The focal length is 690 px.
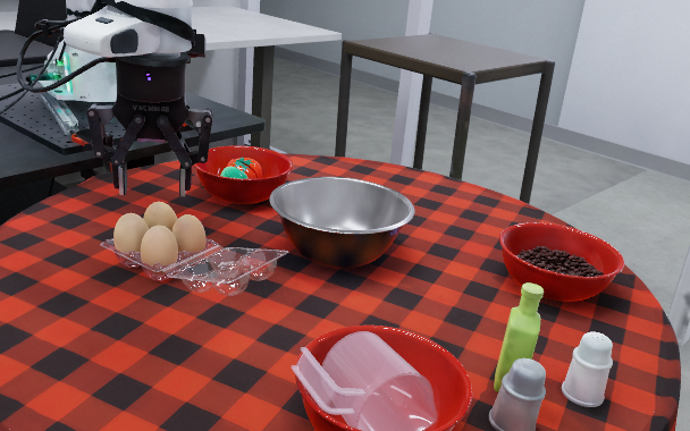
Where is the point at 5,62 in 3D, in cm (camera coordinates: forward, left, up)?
(171.0, 84.4, 37.9)

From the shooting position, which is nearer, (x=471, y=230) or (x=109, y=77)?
(x=471, y=230)

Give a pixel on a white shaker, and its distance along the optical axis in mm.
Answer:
(583, 385), 692 mm

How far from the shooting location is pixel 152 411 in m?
0.64

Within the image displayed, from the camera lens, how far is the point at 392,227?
2.891ft

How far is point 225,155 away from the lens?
1.17m

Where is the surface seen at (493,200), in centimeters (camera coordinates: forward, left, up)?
(121.4, -26.2, 2.7)

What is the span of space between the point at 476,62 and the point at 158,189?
1.24 meters

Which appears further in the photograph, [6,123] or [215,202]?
[6,123]

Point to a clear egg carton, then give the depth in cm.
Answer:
(244,263), 83.5 cm

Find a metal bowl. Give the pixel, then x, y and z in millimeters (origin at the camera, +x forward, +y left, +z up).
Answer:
[330, 231], at (855, 18, -20)

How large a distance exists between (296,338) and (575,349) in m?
0.30

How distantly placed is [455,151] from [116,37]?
4.638 feet

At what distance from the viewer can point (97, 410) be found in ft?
2.07

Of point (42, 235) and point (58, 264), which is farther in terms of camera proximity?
point (42, 235)

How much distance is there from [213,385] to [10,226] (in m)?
0.46

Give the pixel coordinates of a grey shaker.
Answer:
[526, 374]

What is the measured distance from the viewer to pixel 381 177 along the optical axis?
1.27 metres

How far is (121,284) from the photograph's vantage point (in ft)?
2.75

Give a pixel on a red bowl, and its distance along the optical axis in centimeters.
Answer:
(508,239), 96.2 centimeters

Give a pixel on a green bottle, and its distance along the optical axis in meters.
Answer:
(516, 328), 0.673 meters

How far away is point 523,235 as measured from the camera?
3.223 ft

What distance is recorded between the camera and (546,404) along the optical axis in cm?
69.8
